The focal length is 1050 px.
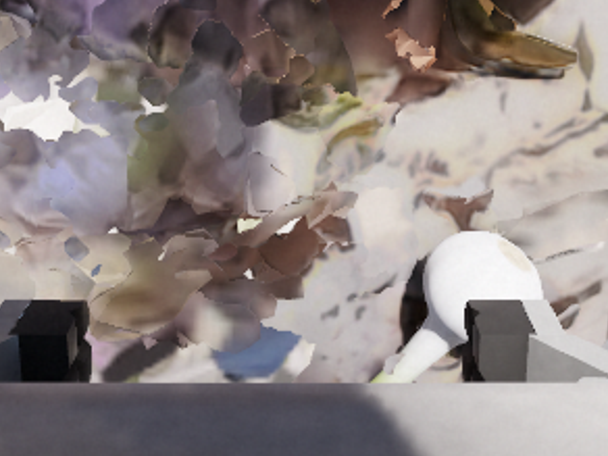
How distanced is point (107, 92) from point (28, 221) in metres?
0.053

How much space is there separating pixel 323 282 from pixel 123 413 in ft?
0.933

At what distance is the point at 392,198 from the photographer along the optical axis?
418mm

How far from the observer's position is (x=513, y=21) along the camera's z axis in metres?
0.391

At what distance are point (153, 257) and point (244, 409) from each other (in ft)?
0.780

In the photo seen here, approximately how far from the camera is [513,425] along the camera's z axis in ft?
0.438

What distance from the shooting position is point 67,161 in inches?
13.85

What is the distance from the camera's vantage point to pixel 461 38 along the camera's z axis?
1.286 feet

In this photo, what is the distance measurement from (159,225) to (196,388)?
0.256 meters

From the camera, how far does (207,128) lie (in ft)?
1.222

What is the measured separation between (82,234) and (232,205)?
6.0 cm

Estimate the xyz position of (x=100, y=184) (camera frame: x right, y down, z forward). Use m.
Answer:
(-0.068, -0.015, 0.354)

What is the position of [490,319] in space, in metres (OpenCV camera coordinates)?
(0.032, 0.016, 0.183)

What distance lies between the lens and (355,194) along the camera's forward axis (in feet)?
1.300

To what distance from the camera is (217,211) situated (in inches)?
15.67

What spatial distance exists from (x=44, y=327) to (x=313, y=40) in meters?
0.224

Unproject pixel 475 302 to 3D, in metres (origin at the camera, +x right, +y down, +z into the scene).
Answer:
(0.031, 0.013, 0.190)

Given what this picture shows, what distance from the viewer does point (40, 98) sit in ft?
1.220
